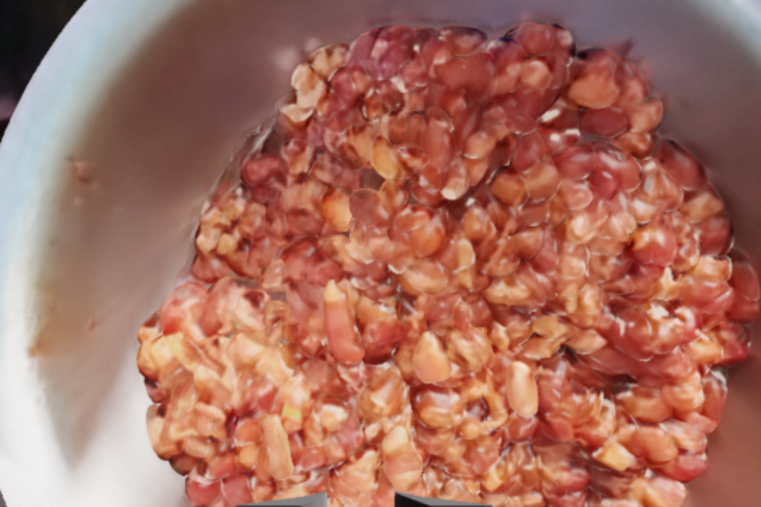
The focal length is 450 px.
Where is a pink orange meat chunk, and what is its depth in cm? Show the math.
Location: (405, 454)
Edge pixels: (387, 432), (415, 488)
Apparent span = sqrt((415 - 387)**2 + (488 - 432)**2) = 63 px
Physical span ~ 3.7 cm
Distance from the camera = focal length * physical span / apparent span = 450 * 3.7 / 63 = 26.4 cm
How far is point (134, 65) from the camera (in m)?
0.235
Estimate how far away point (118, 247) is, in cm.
28.2
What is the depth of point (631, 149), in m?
0.281
